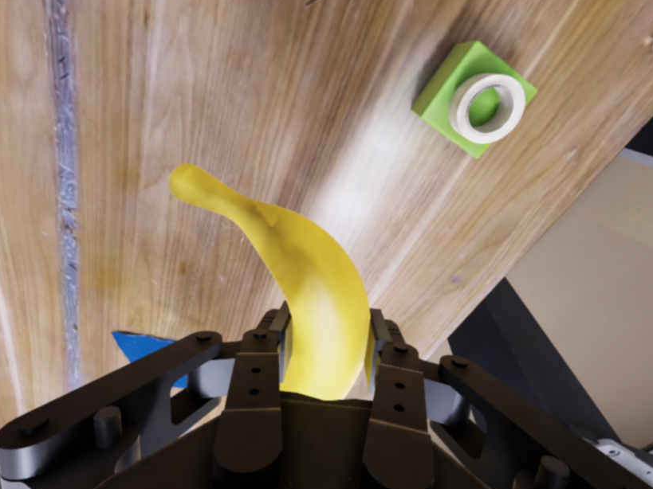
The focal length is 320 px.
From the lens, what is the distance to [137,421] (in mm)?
79

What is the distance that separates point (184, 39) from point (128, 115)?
0.089 meters

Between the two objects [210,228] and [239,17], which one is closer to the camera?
[239,17]

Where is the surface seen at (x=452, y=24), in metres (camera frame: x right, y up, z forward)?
(0.093, 0.163, 0.249)

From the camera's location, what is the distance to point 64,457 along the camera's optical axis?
0.064 m

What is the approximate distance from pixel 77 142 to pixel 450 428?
15.31 inches

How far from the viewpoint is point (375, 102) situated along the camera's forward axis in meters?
0.278

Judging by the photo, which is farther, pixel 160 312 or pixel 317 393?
pixel 160 312

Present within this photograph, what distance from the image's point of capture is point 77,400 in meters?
0.072

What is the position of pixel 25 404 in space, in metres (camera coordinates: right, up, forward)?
(-0.547, -0.292, 0.551)

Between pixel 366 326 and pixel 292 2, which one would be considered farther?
pixel 292 2

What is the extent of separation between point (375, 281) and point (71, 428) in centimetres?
32.1

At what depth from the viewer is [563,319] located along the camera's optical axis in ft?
4.707

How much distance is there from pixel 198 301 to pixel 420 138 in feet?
1.043

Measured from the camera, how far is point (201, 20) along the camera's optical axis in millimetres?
258

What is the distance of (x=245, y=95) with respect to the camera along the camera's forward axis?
0.282 metres

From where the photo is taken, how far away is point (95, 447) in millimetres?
68

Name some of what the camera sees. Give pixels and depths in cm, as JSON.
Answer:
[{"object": "yellow banana", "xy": [332, 278], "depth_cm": 11.7}, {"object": "green block", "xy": [429, 111], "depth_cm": 23.1}]
